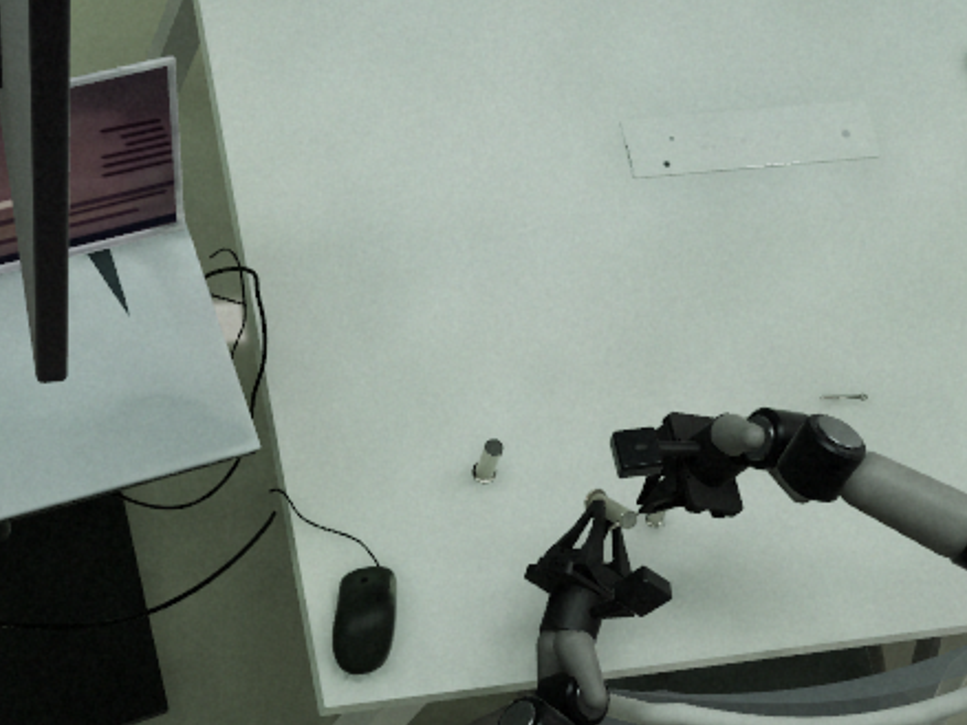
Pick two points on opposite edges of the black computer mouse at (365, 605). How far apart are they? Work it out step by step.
Actual size ≈ 11.3 cm
Opposite edges: (361, 673), (368, 566)
Apparent size = √((368 - 361)² + (673 - 566)²) = 107 px
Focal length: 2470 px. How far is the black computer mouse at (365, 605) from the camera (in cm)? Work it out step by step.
Distance from the camera = focal length × actual size / apparent size = 2470 × 11.3 / 107 = 260.9 cm
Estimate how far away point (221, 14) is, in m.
2.751
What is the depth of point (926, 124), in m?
2.828
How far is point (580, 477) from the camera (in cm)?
260.3
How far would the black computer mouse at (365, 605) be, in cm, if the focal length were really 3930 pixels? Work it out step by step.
Distance from the camera = focal length × actual size / apparent size = 3930 × 11.3 / 107 = 415.0 cm
